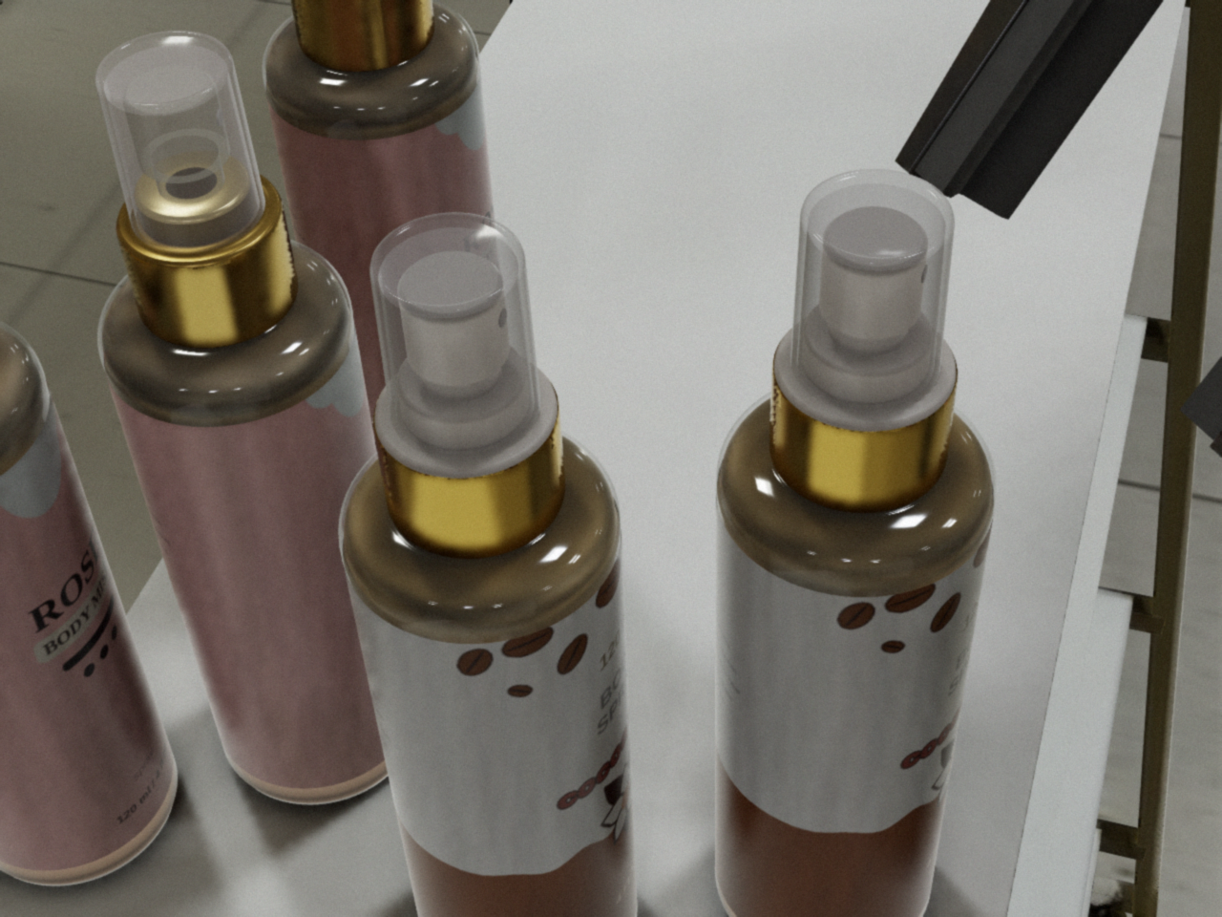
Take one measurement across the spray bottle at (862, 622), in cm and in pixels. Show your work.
Physical span ≈ 4.1 cm
Edges: (715, 622), (975, 623)
Span in the image = √((975 − 715)² + (623 − 622)²) = 260 px
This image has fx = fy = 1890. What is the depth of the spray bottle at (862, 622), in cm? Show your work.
Depth = focal length × physical span ÷ span in the image = 1890 × 4.1 ÷ 260 = 29.8 cm
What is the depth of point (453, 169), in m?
0.370
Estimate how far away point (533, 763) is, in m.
0.294
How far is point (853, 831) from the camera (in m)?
0.318
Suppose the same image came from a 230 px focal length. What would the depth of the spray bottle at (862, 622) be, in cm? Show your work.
Depth = focal length × physical span ÷ span in the image = 230 × 4.1 ÷ 260 = 3.6 cm
